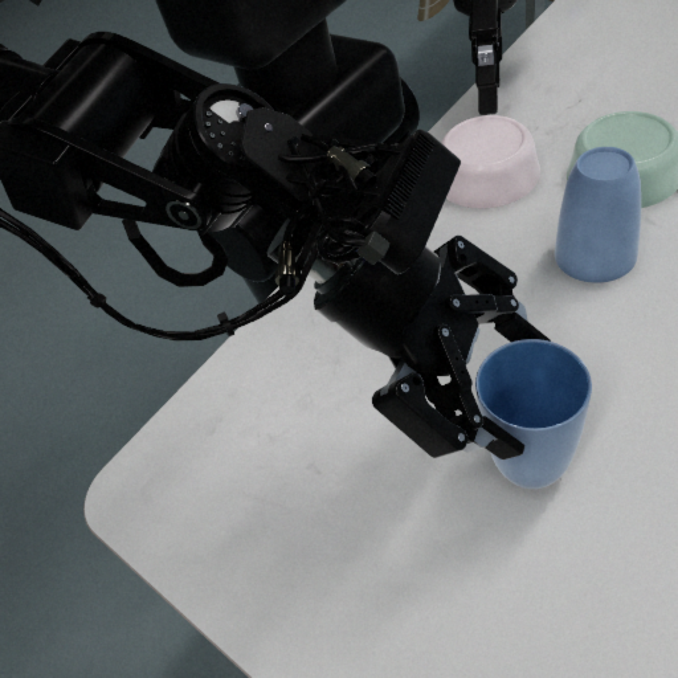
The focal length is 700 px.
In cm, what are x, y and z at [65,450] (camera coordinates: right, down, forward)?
(-63.2, 25.9, 162.8)

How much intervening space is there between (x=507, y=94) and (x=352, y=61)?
199mm

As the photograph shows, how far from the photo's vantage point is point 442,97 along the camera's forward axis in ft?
7.348

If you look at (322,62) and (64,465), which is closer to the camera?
(322,62)

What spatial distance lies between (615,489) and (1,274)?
79.12 inches

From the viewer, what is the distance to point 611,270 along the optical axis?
651 mm

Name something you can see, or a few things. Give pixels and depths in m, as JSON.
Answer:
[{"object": "blue cup", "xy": [584, 221], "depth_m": 0.620}]

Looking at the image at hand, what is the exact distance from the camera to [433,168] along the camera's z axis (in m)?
0.382

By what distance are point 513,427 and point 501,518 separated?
0.111m

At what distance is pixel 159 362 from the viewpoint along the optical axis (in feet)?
5.737

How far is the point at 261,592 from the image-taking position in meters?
0.536

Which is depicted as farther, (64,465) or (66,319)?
(66,319)

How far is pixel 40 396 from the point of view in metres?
1.754

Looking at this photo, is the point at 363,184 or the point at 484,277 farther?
the point at 484,277

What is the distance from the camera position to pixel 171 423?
2.157ft

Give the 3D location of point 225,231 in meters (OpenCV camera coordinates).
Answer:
(-0.144, -0.137, 0.897)

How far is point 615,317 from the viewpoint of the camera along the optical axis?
63.5 centimetres

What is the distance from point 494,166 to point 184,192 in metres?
0.438
